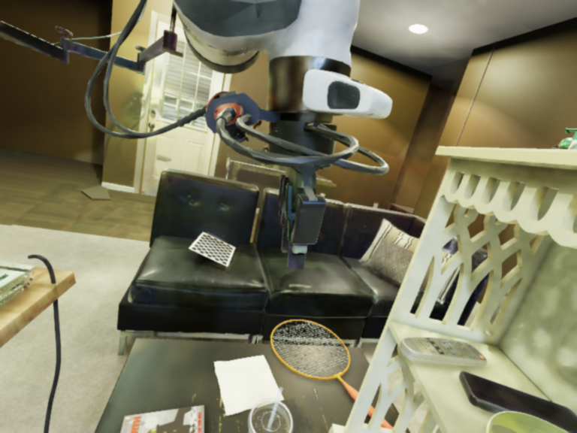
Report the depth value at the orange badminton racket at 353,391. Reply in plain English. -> About 32.4 inches from the camera.
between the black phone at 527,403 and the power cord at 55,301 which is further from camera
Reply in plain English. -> The power cord is further.
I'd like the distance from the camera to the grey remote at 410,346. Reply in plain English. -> Estimated at 17.3 inches.
